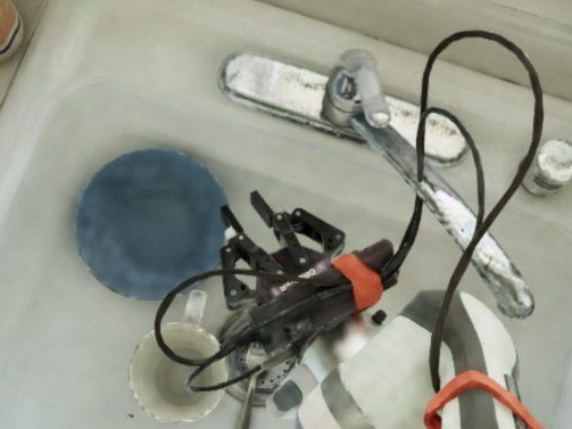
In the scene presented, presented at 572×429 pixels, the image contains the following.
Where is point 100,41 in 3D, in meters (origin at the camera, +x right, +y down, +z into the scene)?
(-0.182, -0.170, 0.808)

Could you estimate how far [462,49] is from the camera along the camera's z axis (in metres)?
0.816

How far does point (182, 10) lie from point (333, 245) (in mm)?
278

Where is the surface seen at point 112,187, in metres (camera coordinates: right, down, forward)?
(-0.198, -0.031, 0.942)

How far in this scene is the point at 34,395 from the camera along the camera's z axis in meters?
0.918

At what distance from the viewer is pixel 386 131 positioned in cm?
71.9

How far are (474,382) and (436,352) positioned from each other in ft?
0.152

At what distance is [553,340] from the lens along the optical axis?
81.3cm

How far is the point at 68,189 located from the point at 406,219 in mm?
377

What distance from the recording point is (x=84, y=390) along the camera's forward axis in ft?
3.049

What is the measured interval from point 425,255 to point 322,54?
0.943ft

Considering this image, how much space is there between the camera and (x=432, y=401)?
51.7cm

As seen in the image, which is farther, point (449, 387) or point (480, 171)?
point (480, 171)

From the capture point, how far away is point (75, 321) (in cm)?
93.8

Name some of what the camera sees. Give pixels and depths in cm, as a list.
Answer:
- air gap cap (548, 170): 74.5 cm

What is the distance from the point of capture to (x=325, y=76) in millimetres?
795

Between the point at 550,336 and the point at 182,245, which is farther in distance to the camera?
the point at 182,245

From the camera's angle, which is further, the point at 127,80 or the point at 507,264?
the point at 127,80
